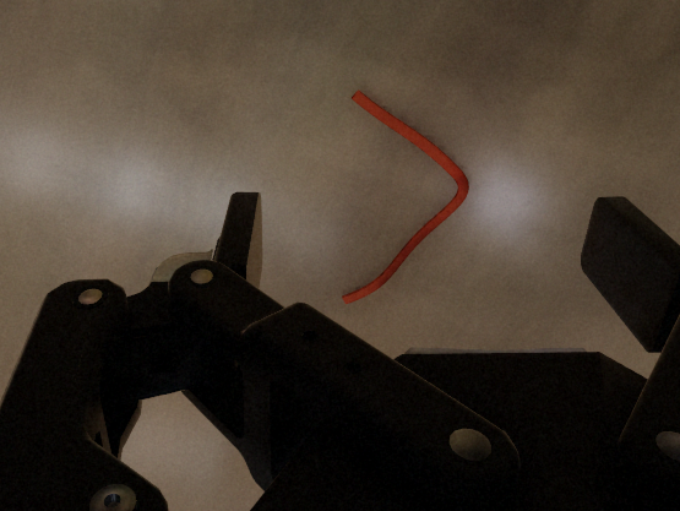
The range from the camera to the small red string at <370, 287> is 212 mm.
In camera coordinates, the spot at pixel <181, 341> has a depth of 108 mm.
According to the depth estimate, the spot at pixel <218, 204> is 196 mm from the camera.
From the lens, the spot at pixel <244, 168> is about 190 mm away.
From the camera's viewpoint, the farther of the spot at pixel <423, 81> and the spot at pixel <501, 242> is the spot at pixel <501, 242>.
